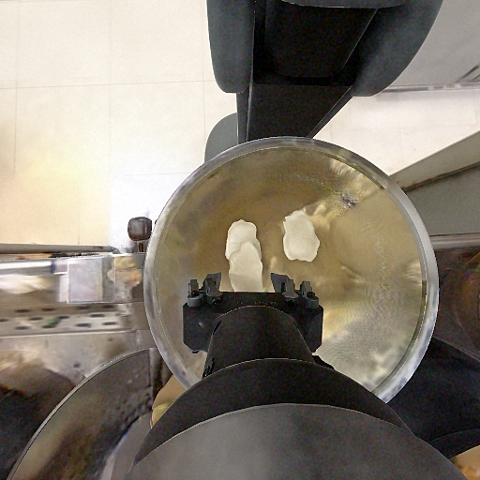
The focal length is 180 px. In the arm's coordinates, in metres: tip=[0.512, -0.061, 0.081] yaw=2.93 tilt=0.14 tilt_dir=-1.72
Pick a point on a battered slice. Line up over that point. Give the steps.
Battered slice: pixel (250, 281)
Going straight down, the gripper lands at: (245, 273)
Gap right in the picture ≈ 0.007 m
Gap up in the picture ≈ -0.012 m
Picture right, in the arm's axes = (cos(yaw), sin(yaw)) = (cos(2.93), sin(2.93)) = (-0.978, 0.210)
Picture up, in the arm's axes = (-sin(yaw), cos(yaw)) = (-0.210, -0.978)
Move = gap right · picture right + gap up · picture up = 0.007 · (-0.978, 0.210) + (-0.012) · (-0.210, -0.978) = (-0.004, 0.013) m
Target = tip + move = (0.512, -0.061) + (-0.004, 0.013) = (0.508, -0.048) m
Distance to move = √((-0.004)² + 0.013²) = 0.014 m
Lined up before moving (within 0.02 m)? 0.014 < 0.02, so yes
